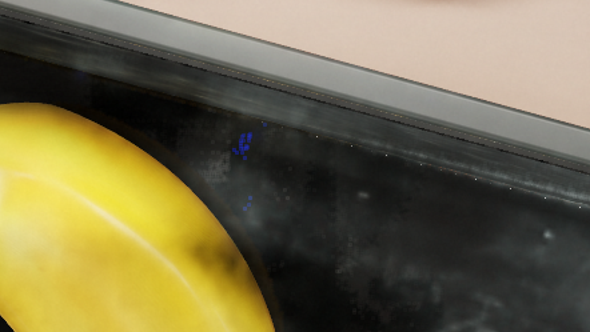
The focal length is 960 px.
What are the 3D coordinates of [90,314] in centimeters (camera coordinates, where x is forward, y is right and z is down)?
(15.9, -3.3, 2.4)

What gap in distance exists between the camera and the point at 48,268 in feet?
0.525

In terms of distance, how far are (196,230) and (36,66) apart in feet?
0.176

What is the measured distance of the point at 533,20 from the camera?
0.195m

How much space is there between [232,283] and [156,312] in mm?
14

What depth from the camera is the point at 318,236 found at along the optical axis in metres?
0.196

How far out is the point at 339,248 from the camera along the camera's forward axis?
7.71 inches

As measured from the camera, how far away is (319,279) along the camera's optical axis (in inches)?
7.72

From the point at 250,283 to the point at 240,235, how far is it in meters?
0.022

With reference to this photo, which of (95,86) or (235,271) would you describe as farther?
(95,86)

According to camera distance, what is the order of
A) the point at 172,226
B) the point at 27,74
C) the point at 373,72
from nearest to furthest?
the point at 373,72 → the point at 172,226 → the point at 27,74

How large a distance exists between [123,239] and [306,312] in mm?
53

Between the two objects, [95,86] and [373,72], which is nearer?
[373,72]

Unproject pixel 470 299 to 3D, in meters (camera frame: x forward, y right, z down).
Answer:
(0.197, 0.036, 0.027)

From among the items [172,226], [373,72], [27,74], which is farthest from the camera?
[27,74]

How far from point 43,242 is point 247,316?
0.036m

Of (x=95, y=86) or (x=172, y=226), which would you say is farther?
(x=95, y=86)

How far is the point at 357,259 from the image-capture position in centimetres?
19.6

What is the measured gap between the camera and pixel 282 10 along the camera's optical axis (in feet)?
0.638

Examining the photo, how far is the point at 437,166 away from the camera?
0.194 meters

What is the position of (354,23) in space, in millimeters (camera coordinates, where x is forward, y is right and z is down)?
(195, 12, -29)

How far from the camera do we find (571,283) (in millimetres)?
197

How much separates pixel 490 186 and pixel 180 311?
72 mm
